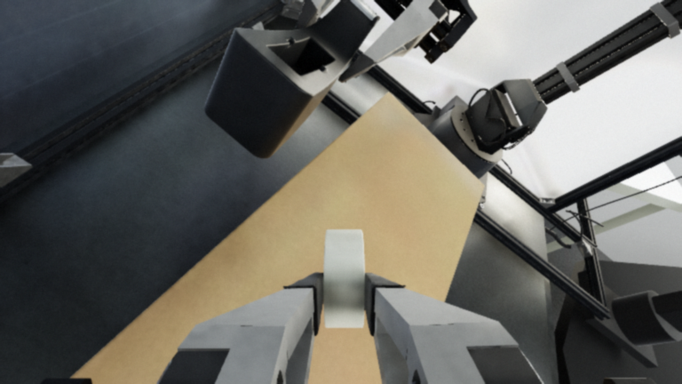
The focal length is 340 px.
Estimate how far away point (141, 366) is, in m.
0.19
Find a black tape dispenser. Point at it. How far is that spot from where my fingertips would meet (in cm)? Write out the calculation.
Where the fingertips would meet: pixel (343, 279), depth ≈ 16.6 cm
Black tape dispenser: pixel (290, 88), depth ≈ 18.7 cm
Ahead = object depth − fingertip depth = 18.7 − 16.6 = 2.1 cm
Right of the fingertips ≈ -2.9 cm
Down from the fingertips ≈ -9.9 cm
Straight-line distance = √(ahead² + right² + down²) = √(2.1² + (-2.9)² + (-9.9)²) = 10.5 cm
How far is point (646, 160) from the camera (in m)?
0.63
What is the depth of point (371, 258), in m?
0.30
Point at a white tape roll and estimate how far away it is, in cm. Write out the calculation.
Location: (342, 286)
Edges: (343, 229), (343, 328)
Size in pixels = 328 − 229 = 99 px
True size ≈ 4.8 cm
Distance from the camera = focal length × true size / size in pixels = 340 × 4.8 / 99 = 16.5 cm
